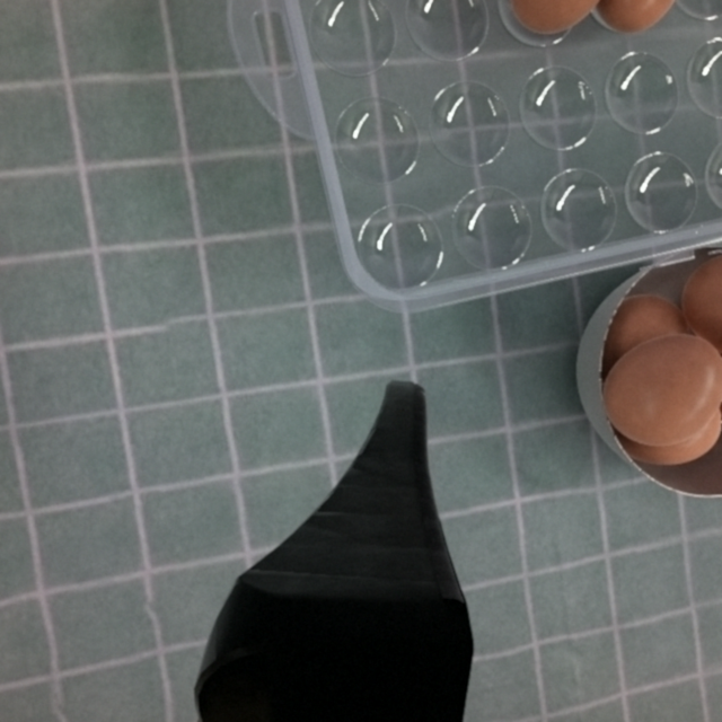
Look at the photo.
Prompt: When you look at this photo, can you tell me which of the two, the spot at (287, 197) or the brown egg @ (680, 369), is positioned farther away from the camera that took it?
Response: the spot at (287, 197)

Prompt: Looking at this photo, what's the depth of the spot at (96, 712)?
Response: 259 mm

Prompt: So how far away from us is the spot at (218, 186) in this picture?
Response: 260 mm

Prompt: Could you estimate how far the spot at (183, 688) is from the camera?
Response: 265 mm

